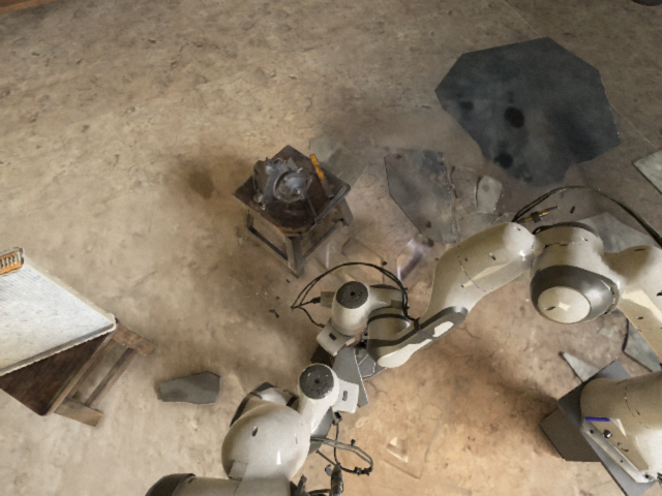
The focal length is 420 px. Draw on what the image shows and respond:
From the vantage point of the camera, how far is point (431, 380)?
1277mm

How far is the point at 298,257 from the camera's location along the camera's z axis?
1.31 meters

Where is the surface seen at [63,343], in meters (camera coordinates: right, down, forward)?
(-0.670, 0.240, 1.045)

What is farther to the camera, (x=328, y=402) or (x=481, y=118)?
(x=481, y=118)

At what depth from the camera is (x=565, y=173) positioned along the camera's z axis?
1.64m

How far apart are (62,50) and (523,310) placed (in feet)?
7.33

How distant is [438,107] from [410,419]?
4.113 ft

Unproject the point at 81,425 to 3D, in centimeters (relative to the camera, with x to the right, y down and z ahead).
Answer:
(-72.3, 51.4, 120.7)

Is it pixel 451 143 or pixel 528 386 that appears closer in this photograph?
pixel 528 386

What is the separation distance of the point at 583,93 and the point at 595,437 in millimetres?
1505

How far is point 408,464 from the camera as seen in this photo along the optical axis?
1.17 meters

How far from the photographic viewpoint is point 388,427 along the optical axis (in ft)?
3.99

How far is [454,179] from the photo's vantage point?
1615mm

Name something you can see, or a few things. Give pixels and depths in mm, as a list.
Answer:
- small wooden stool [49, 395]: 995 mm

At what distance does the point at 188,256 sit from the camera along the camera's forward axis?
4.761 ft

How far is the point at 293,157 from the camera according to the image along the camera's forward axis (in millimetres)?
1315

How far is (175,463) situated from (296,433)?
0.80 m

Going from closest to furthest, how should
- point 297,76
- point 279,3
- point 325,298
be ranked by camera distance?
point 325,298
point 297,76
point 279,3
